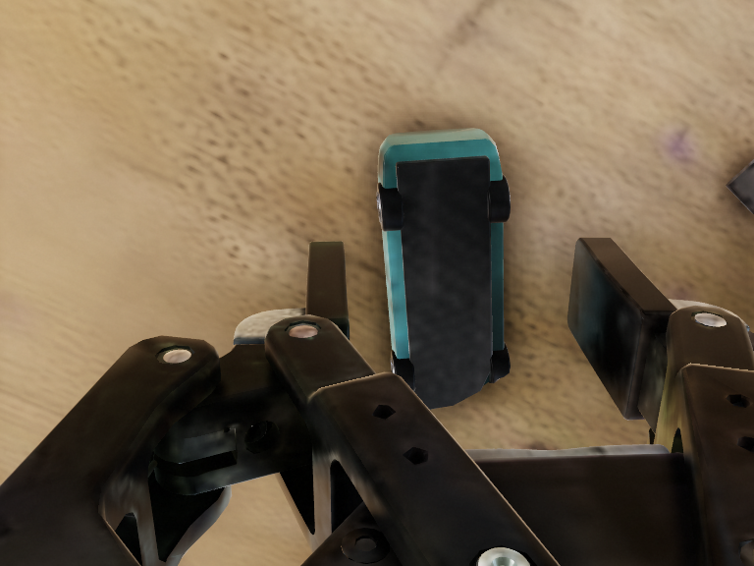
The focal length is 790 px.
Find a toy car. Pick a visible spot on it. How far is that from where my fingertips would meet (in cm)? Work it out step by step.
Where the fingertips would meet: at (456, 276), depth ≈ 17.0 cm
Toy car: at (425, 262), depth ≈ 17.4 cm
Ahead = object depth − fingertip depth = 17.4 − 17.0 = 0.4 cm
Right of the fingertips ≈ -0.6 cm
Down from the fingertips ≈ -0.3 cm
Total distance = √(ahead² + right² + down²) = √(0.4² + (-0.6)² + (-0.3)²) = 0.8 cm
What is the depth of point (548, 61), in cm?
18.3
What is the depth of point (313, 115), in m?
0.181
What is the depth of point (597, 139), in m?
0.188
